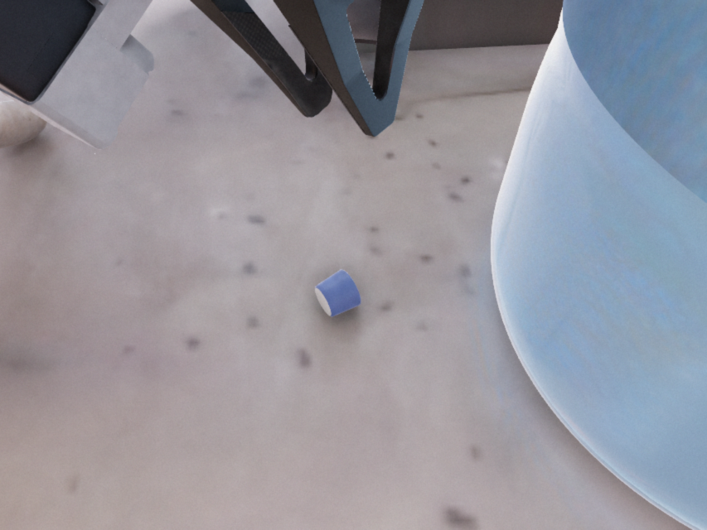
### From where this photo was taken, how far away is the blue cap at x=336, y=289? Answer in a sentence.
In camera coordinates, the blue cap at x=336, y=289 has a depth of 0.274 metres.

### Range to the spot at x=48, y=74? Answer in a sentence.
The z-distance from the camera to the spot at x=48, y=74 is 0.144 metres.

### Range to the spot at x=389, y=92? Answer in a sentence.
From the viewpoint of this photo, the spot at x=389, y=92 is 0.222 metres away.

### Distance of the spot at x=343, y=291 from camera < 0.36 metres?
yes

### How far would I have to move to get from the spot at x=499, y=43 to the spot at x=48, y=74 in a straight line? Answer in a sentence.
The spot at x=48, y=74 lies at a distance from the spot at x=499, y=43 of about 0.390 metres.

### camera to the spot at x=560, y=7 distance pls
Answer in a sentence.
The spot at x=560, y=7 has a depth from the camera of 0.445 metres.

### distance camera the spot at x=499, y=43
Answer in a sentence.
In this image, the depth of the spot at x=499, y=43 is roughly 0.459 metres.

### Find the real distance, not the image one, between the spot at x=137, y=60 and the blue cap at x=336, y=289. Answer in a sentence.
Going straight from the spot at x=137, y=60 to the blue cap at x=336, y=289 covers 0.143 metres.

